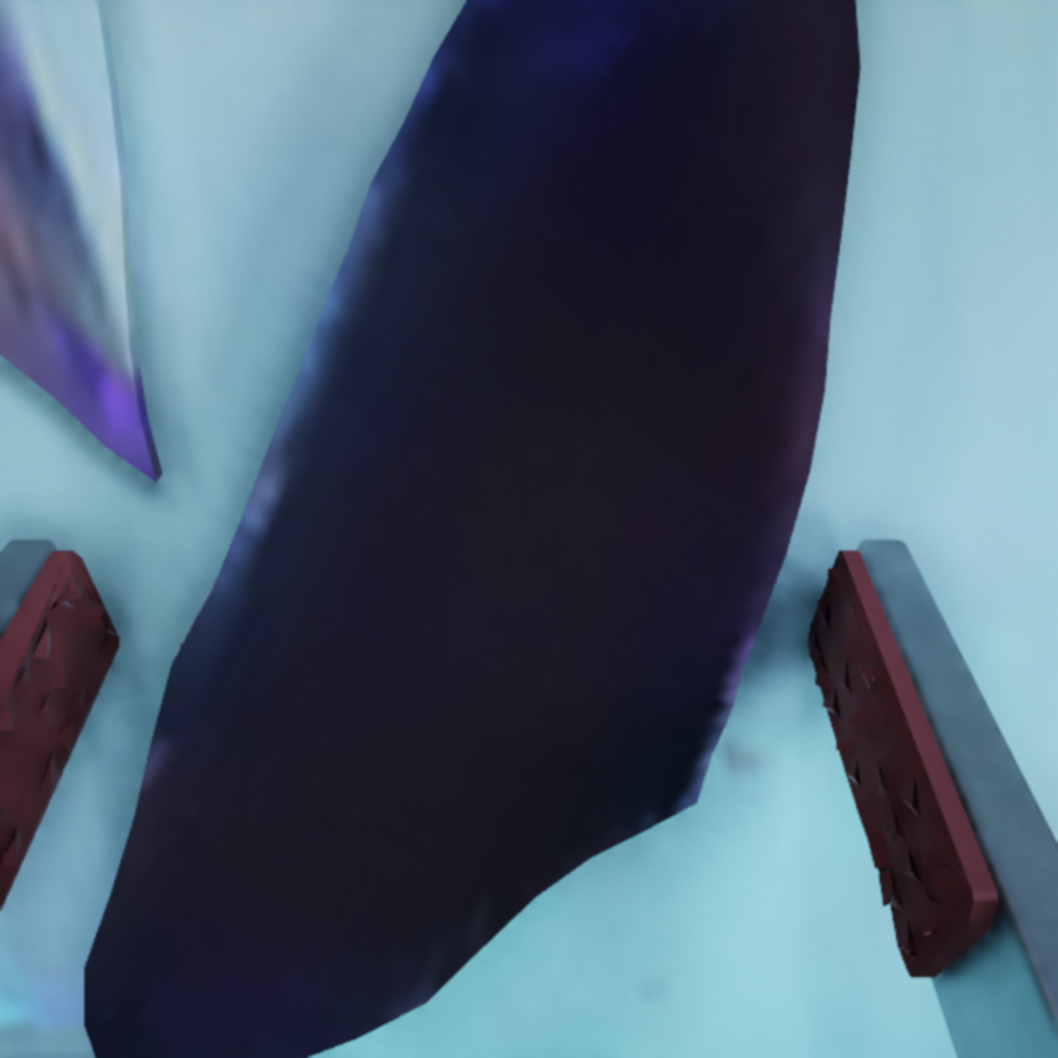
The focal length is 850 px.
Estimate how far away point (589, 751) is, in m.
0.091
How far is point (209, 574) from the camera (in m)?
0.105
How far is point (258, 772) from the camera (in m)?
0.085
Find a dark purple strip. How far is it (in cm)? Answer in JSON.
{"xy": [567, 262], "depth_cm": 7.7}
